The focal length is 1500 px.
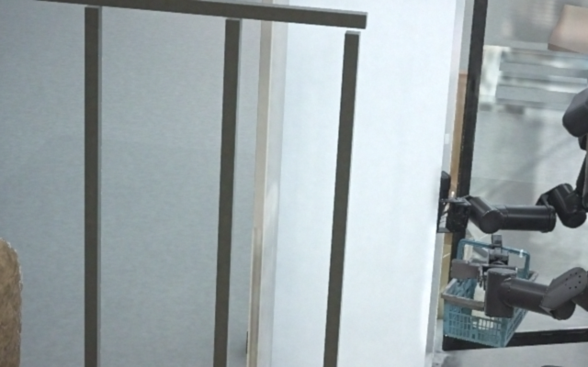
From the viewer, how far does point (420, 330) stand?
4.13 meters

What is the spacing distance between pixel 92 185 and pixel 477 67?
1.51m

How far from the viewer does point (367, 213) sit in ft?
13.24

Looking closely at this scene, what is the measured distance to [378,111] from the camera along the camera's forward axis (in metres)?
3.94

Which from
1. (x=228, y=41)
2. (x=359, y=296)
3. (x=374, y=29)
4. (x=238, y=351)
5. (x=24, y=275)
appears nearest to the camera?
(x=228, y=41)

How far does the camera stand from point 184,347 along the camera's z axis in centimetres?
501.7

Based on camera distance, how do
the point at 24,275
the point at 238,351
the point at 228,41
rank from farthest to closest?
the point at 24,275
the point at 238,351
the point at 228,41

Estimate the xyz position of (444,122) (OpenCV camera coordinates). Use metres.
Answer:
(0.392, -0.159, 3.917)

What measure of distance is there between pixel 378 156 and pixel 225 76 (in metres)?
0.92

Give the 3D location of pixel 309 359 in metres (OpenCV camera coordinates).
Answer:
(0.043, 0.494, 4.212)

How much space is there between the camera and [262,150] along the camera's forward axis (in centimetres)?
372.1

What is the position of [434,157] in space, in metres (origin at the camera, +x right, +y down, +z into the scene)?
(0.369, -0.069, 3.953)

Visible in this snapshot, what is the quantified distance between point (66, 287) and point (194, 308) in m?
0.49

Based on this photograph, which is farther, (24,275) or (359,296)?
(24,275)

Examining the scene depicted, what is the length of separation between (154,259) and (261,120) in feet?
6.91

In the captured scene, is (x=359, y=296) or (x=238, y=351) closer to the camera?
(x=359, y=296)

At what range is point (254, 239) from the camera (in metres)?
3.81

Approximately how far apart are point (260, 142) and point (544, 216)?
1016 mm

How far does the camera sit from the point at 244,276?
559.2cm

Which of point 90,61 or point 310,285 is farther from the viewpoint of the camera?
point 310,285

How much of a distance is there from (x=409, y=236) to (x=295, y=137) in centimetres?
40.8

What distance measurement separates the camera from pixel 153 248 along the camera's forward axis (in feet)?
19.05

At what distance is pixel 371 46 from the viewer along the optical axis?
3881 mm
